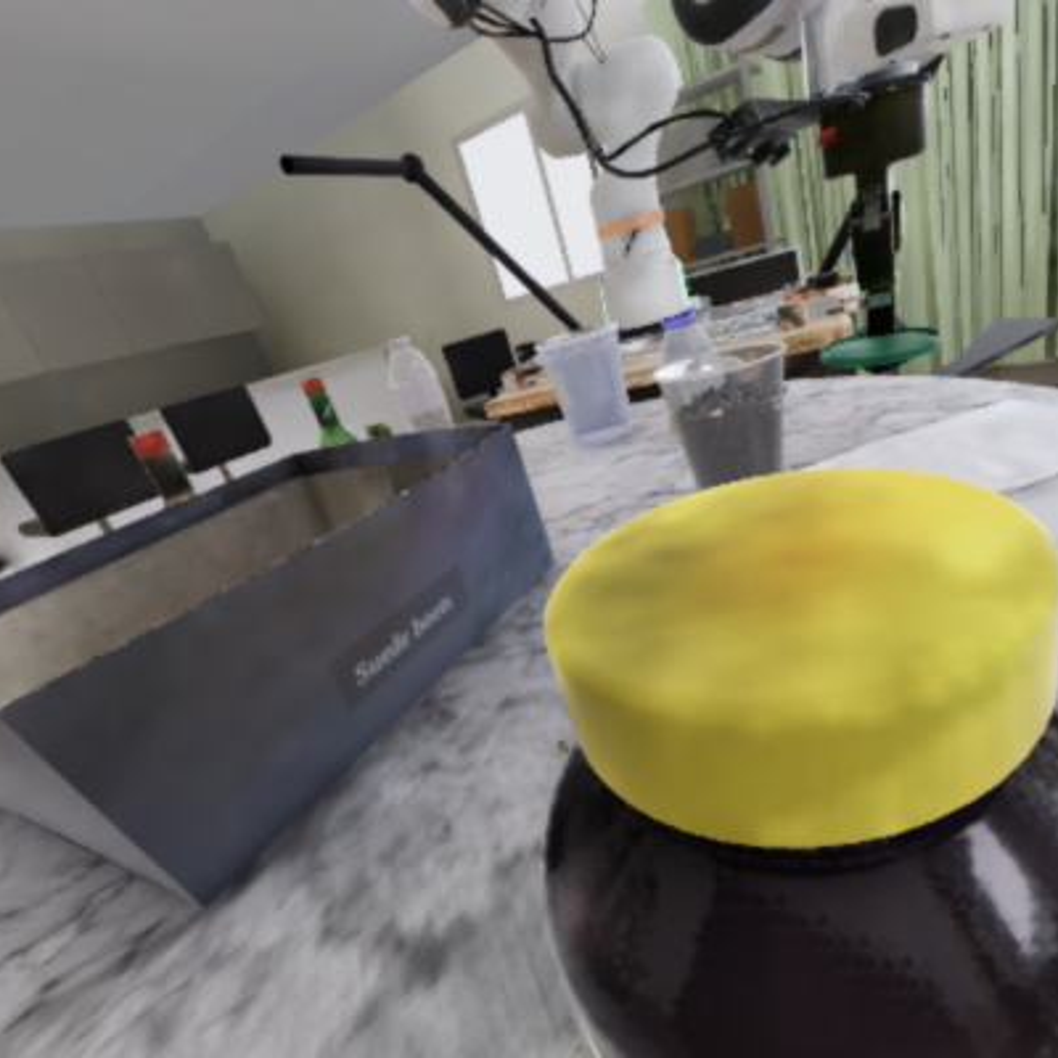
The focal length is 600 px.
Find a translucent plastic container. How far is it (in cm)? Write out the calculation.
Pixel: (596, 368)
Edges: (577, 339), (607, 441)
Span in pixels = √((607 - 577)² + (441 - 339)²) = 106 px
Physical span ≈ 13.5 cm
Distance from the camera = focal length · physical span / span in pixels = 600 · 13.5 / 106 = 76.4 cm
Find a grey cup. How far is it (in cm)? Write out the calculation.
Pixel: (723, 416)
Edges: (674, 428), (782, 403)
Span in pixels = √((782 - 674)² + (428 - 403)²) = 111 px
Physical span ≈ 7.7 cm
Distance from the camera = focal length · physical span / span in pixels = 600 · 7.7 / 111 = 41.6 cm
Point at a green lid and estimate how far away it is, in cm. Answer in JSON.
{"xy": [921, 339], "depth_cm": 46.1}
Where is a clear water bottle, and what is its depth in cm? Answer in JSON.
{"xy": [411, 371], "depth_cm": 79.1}
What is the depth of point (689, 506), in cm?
9.2
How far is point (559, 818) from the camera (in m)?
0.082
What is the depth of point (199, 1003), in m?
0.214
